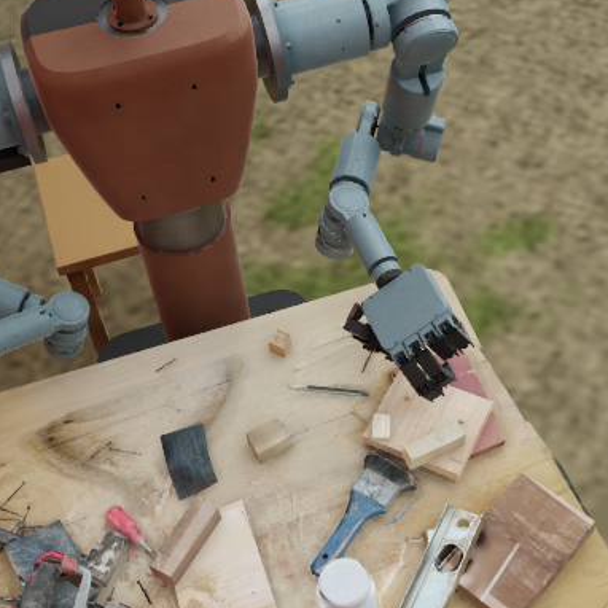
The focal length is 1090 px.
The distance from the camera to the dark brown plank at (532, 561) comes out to 1.44 meters.
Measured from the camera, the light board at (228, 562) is 1.50 meters away.
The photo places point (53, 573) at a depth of 1.47 meters.
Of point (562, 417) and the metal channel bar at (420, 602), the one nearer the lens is the metal channel bar at (420, 602).
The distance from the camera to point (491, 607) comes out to 1.41 meters.
